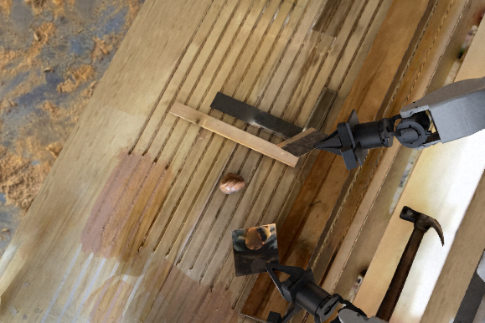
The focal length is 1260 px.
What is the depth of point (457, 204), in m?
2.775
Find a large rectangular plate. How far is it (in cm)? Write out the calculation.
Position in the image: (246, 258)
Edge pixels: (233, 252), (277, 247)
Apparent size = √((277 - 233)² + (252 - 247)²) = 44 px
Real size ≈ 9.4 cm
Depth = focal length × real size / apparent size = 1260 × 9.4 / 44 = 269.2 cm
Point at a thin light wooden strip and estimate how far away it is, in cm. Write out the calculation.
Position in the image: (253, 140)
Edge pixels: (172, 106), (297, 161)
Apparent size = √((297 - 172)² + (161 - 106)²) = 137 px
Real size ≈ 31.2 cm
Depth = focal length × real size / apparent size = 1260 × 31.2 / 137 = 286.9 cm
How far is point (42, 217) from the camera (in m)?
2.776
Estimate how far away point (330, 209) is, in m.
2.749
